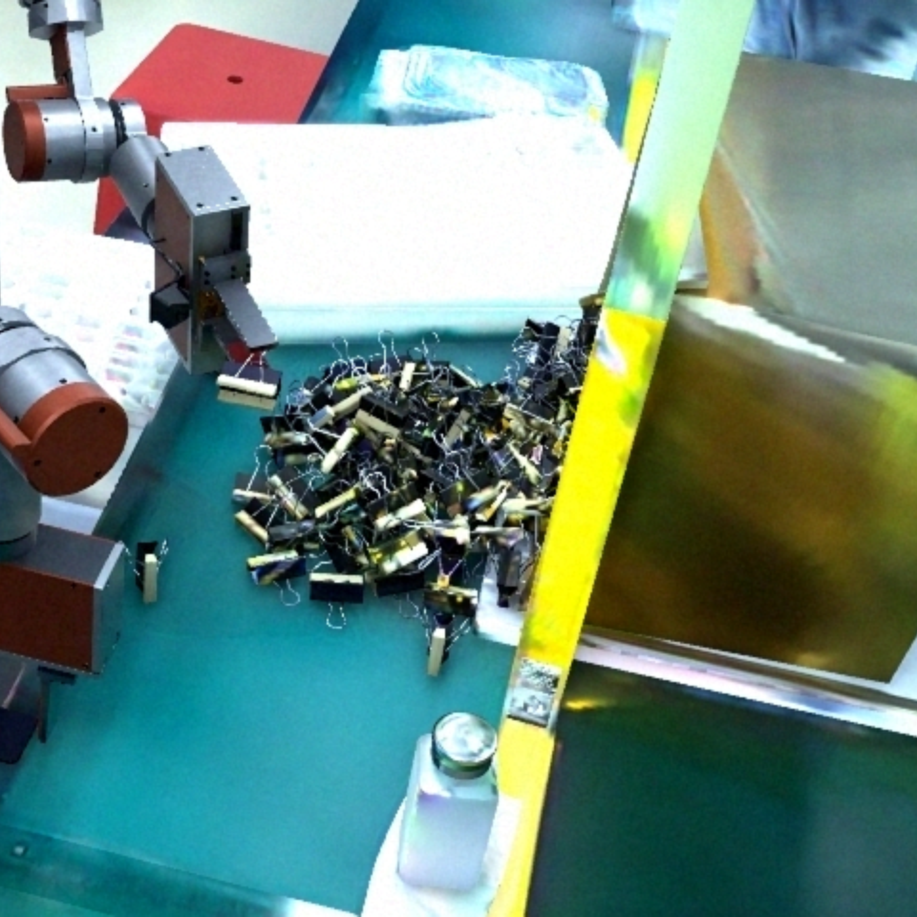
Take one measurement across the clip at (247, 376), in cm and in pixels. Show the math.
Physical size: about 4.3 cm
Edge pixels: (221, 371), (280, 383)
Size in pixels = sqrt((280 - 221)^2 + (383 - 371)^2) = 60 px
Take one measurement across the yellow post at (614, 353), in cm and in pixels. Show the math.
Physical size: about 4.1 cm
Edge pixels: (592, 348), (655, 365)
Size in pixels = sqrt((655 - 592)^2 + (365 - 348)^2) = 65 px
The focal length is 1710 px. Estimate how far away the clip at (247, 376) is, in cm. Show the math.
Distance = focal length * physical size / size in pixels = 1710 * 4.3 / 60 = 122.5 cm
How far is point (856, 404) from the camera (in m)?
1.151
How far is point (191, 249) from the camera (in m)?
1.246
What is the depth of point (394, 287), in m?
1.583
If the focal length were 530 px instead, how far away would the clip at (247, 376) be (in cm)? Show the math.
Distance = focal length * physical size / size in pixels = 530 * 4.3 / 60 = 38.0 cm
